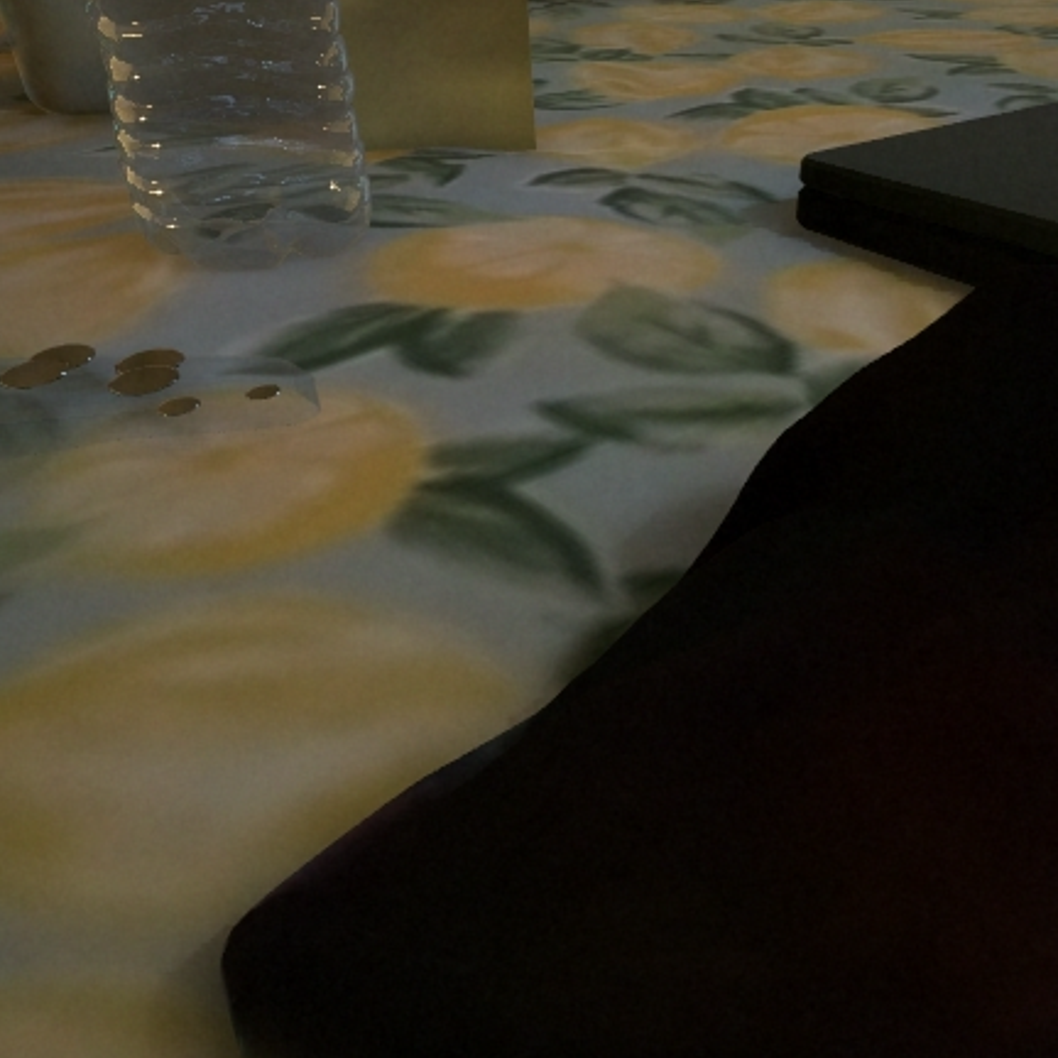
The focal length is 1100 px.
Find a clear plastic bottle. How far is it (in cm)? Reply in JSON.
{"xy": [209, 123], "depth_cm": 26.1}
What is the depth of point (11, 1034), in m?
0.12
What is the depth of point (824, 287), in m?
0.29
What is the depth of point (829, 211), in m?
0.32
